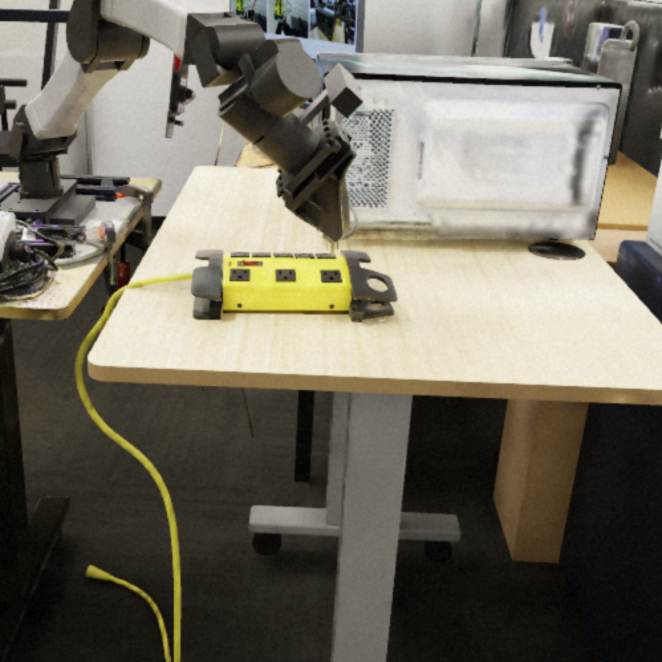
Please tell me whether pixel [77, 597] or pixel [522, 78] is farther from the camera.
pixel [77, 597]
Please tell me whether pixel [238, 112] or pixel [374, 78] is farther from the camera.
pixel [374, 78]
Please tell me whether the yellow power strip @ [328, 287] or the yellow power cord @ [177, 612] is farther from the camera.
the yellow power cord
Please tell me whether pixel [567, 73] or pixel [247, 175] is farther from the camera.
pixel [247, 175]
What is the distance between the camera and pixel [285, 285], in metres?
1.03 m
